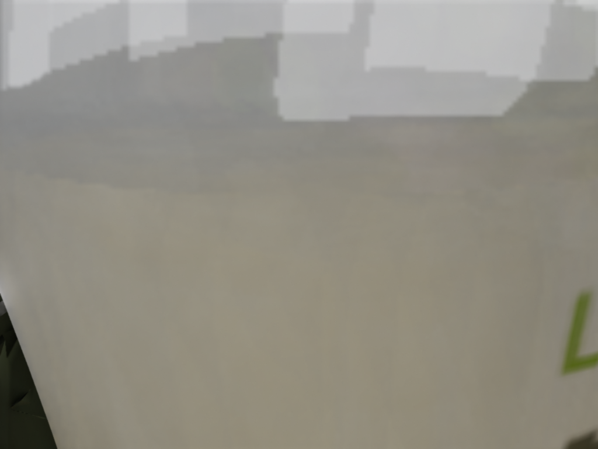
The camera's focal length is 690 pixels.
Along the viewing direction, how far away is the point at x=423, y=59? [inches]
Depth: 1.2 inches.
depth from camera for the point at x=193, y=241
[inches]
Approximately 1.3 inches.
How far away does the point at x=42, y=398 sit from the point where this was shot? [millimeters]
52 millimeters or so.
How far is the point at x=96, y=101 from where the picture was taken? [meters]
Roughly 0.032 meters.
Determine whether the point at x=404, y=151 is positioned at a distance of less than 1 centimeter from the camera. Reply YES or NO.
NO
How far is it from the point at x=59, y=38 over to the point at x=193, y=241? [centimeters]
Around 1.2 centimeters, point to point.
